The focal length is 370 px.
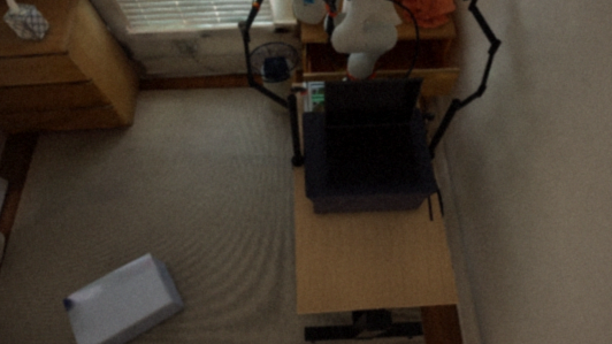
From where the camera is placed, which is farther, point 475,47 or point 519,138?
point 475,47

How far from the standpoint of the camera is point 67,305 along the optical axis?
189.8cm

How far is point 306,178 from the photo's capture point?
1435mm

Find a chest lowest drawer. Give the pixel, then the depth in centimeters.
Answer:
(78,115), 248.6 centimeters

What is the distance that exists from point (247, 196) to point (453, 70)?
1.40 m

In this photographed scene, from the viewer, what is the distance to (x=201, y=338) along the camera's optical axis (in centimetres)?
202.2

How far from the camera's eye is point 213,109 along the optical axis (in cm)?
270.9

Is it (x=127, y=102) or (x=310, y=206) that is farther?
(x=127, y=102)

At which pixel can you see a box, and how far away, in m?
(121, 293), 1.916 m

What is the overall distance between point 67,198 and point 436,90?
2.35m

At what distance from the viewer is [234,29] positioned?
8.112 ft

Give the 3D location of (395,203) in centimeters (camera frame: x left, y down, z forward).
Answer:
(-35.4, 12.4, 147.0)

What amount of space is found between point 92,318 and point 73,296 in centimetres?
16.5

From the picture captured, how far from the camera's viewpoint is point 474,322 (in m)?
1.86

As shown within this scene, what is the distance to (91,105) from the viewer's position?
2.40 m

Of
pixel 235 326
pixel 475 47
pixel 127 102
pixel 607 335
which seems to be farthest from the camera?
pixel 127 102

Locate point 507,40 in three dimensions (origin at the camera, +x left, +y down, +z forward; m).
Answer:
(-0.839, -0.543, 1.556)

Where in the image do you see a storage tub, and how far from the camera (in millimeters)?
(376, 200), 1442 millimeters

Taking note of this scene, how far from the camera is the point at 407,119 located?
147.5 cm

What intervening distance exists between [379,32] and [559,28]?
0.60m
